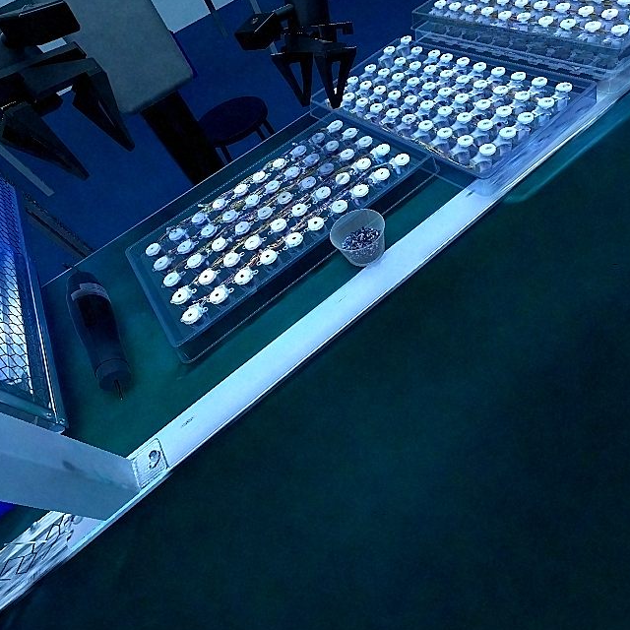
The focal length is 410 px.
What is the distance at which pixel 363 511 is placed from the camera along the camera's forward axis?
38.3 cm

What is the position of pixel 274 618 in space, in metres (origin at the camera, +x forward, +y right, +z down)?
(0.370, -0.027, 0.245)

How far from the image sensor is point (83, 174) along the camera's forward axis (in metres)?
0.440

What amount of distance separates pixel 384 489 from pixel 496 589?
4.45 inches

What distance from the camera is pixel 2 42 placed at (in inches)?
15.24

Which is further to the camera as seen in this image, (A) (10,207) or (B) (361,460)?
(A) (10,207)

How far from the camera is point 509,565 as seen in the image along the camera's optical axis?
31.9 centimetres

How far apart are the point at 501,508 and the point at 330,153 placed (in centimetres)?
54.7

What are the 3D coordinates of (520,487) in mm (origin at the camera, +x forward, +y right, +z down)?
(341, 178, 144)

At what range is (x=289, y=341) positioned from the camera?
506mm

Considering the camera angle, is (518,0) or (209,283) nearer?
(209,283)

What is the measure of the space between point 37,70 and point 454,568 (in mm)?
568

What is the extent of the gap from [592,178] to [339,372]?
41.0cm

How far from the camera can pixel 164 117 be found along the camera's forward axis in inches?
39.52

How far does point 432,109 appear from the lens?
0.630 meters

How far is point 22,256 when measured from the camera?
767 mm

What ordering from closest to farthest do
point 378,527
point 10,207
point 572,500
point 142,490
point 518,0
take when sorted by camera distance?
point 572,500, point 378,527, point 142,490, point 518,0, point 10,207
